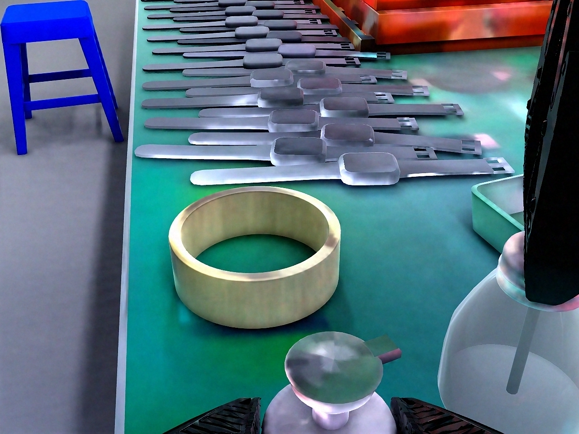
<question>Tell me how far into the scene the tape ring near (226,214) sits, measured from the camera. Answer in a sentence.</question>
<answer>Its depth is about 37.9 cm.</answer>
<question>Out of the surface at (192,231) and the surface at (206,95), which one is the farther away? Tell me briefly.</question>
<answer>Looks like the surface at (206,95).</answer>
<question>From this vantage point, how far off is the surface at (242,179)? Answer in a sentence.</question>
<answer>It's about 45.1 cm away.</answer>
